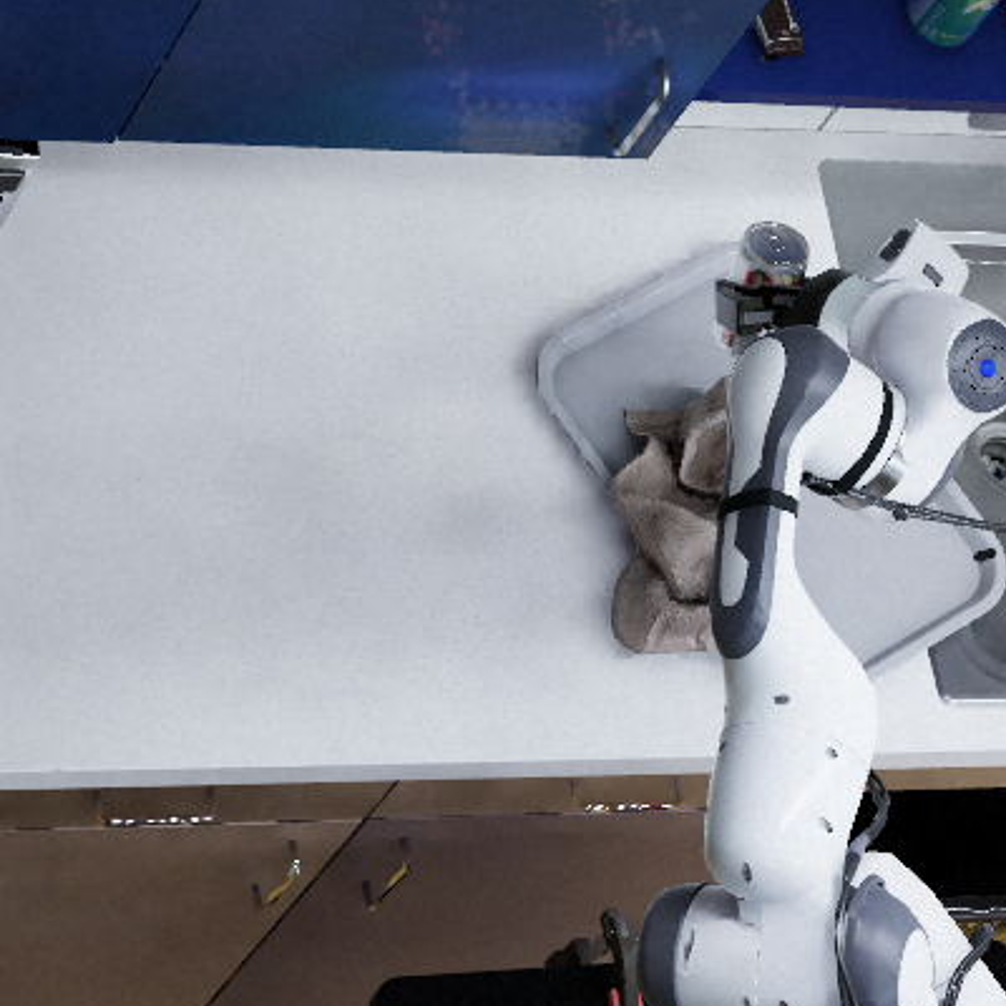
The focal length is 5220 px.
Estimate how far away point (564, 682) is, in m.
4.470
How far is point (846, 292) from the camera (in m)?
3.951
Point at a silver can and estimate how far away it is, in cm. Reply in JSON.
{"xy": [763, 255], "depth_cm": 408.6}
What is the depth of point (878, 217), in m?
4.850
